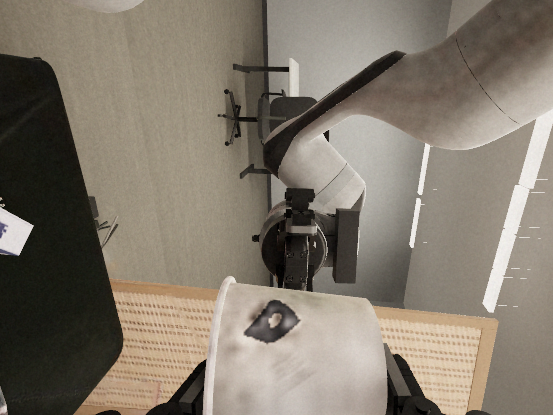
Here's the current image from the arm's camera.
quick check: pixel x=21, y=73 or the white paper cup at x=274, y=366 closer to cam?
white paper cup at x=274, y=366

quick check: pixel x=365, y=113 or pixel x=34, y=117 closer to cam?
pixel x=365, y=113

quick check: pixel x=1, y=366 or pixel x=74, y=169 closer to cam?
pixel x=1, y=366

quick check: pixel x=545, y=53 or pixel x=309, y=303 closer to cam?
pixel x=309, y=303

